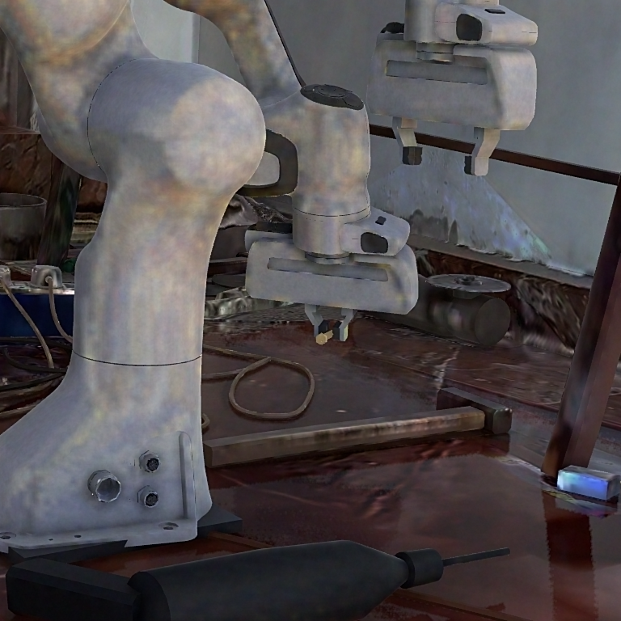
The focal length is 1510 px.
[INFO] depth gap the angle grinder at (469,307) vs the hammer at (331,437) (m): 0.54
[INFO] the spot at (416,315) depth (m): 2.16
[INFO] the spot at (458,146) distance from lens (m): 1.73
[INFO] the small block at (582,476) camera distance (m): 1.45
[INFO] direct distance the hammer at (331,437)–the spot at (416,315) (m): 0.64
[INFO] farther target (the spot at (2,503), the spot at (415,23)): spot at (415,23)
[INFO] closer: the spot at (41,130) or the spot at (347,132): spot at (41,130)
